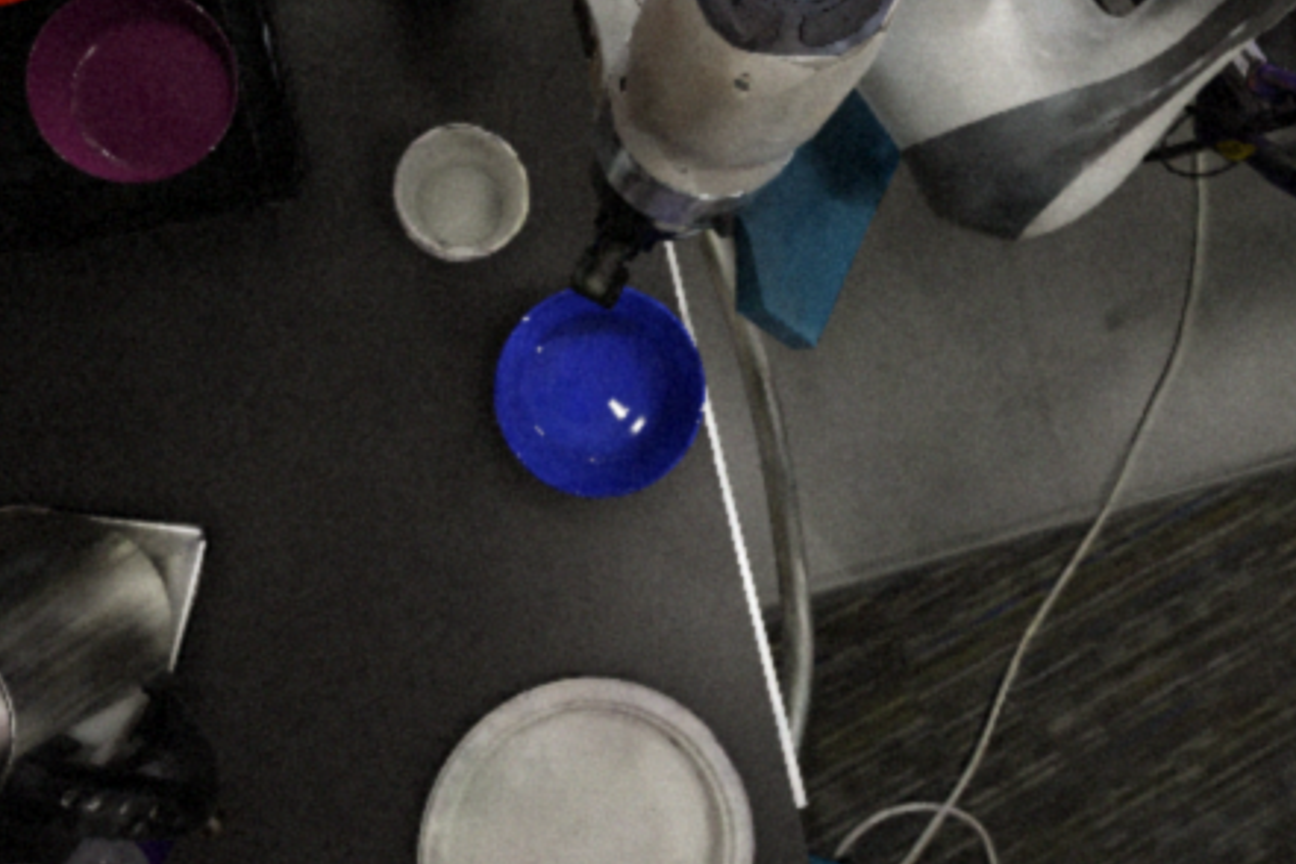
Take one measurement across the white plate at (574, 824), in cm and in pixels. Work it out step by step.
Physical size ≈ 22.2 cm
Opposite edges: (420, 833), (752, 833)
Apparent size = 752 - 420 = 332 px
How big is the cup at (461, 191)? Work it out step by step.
Physical size ≈ 8.3 cm
Opposite edges: (414, 144), (510, 240)
Apparent size = √((510 - 414)² + (240 - 144)²) = 136 px
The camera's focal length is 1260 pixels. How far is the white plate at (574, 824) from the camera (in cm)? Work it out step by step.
Depth = focal length × physical size / apparent size = 1260 × 22.2 / 332 = 84.3 cm
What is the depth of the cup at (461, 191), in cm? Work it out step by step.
Depth = focal length × physical size / apparent size = 1260 × 8.3 / 136 = 76.9 cm
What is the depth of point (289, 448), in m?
0.842
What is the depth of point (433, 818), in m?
0.827
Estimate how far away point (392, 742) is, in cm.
84.5
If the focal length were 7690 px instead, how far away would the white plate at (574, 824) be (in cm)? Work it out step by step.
Depth = focal length × physical size / apparent size = 7690 × 22.2 / 332 = 514.2 cm
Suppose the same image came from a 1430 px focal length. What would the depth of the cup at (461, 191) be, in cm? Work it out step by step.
Depth = focal length × physical size / apparent size = 1430 × 8.3 / 136 = 87.3 cm
